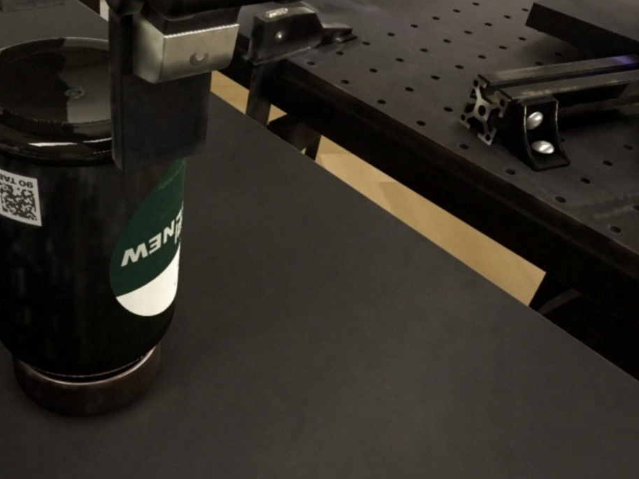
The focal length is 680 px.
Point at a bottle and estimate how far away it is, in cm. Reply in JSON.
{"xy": [36, 155], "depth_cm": 16.3}
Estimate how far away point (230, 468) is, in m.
0.229
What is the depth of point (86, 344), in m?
0.206
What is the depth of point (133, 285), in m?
0.198
